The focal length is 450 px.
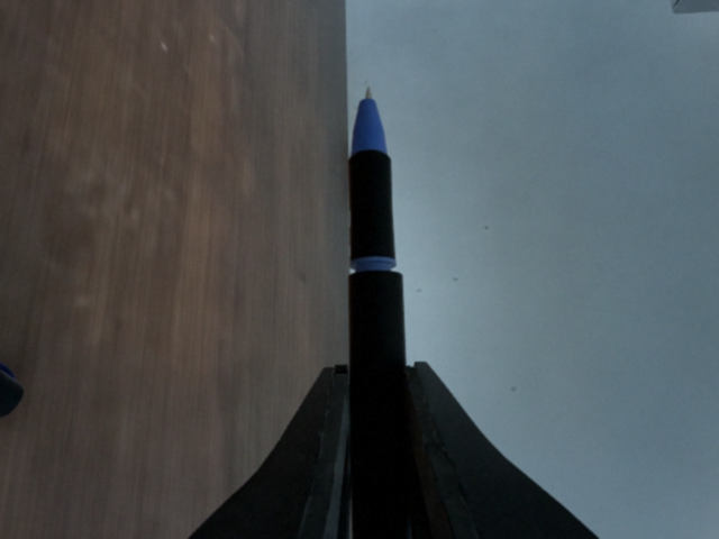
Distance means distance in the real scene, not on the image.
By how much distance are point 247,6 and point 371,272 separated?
30.3 centimetres

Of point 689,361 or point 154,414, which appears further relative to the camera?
point 689,361

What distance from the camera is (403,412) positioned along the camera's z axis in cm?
9.4

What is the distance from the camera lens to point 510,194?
0.516 meters

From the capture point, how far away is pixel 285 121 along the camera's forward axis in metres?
0.374

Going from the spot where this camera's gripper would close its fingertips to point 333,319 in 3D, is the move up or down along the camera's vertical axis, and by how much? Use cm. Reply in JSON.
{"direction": "down", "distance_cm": 2.5}

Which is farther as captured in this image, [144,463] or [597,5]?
[597,5]

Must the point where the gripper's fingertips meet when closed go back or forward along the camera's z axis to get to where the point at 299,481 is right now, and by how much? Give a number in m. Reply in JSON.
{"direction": "back", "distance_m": 0.041}

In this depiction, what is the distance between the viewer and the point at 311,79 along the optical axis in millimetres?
453

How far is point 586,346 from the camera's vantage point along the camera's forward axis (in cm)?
45.8

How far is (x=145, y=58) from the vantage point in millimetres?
208

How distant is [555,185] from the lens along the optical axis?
19.92 inches

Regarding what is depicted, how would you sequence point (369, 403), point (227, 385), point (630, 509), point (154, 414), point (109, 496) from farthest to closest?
point (630, 509) → point (227, 385) → point (154, 414) → point (109, 496) → point (369, 403)

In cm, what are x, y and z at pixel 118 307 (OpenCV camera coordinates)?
(-9.6, 1.5, 18.0)

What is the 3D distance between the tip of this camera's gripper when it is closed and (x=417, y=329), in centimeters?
41.4

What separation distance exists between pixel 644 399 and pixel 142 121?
0.479 metres

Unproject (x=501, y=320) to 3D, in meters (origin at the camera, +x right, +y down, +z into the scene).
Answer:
(0.153, 0.055, 0.485)

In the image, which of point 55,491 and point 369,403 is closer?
point 369,403

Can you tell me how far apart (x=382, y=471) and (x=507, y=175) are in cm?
48.8

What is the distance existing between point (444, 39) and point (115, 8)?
1.604 ft

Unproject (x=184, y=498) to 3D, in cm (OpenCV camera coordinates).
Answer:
(-8.1, 10.6, 20.9)

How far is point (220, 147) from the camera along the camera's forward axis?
10.53 inches

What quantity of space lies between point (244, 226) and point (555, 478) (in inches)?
14.97

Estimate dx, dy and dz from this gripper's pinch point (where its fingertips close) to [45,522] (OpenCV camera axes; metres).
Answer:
(-0.103, 0.055, 0.045)

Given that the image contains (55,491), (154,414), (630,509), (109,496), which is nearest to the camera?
(55,491)

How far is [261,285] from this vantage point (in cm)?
30.4

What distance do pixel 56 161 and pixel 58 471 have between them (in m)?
0.105
